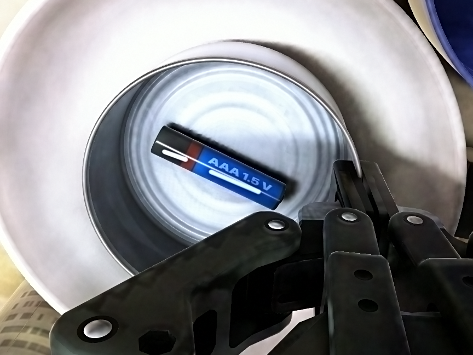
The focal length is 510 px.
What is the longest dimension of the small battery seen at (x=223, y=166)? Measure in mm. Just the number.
48
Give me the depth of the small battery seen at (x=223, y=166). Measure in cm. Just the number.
17.6
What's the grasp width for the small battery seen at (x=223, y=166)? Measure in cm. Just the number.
1.0
